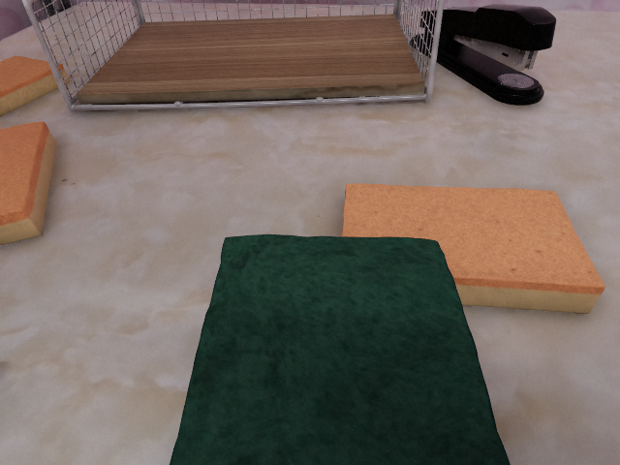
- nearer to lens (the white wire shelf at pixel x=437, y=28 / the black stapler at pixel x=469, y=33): the white wire shelf
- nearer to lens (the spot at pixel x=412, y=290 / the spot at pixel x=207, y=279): the spot at pixel x=412, y=290
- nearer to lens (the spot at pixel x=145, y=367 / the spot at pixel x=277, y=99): the spot at pixel x=145, y=367
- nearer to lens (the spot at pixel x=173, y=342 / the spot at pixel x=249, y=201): the spot at pixel x=173, y=342
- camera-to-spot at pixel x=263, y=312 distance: 11.3 cm
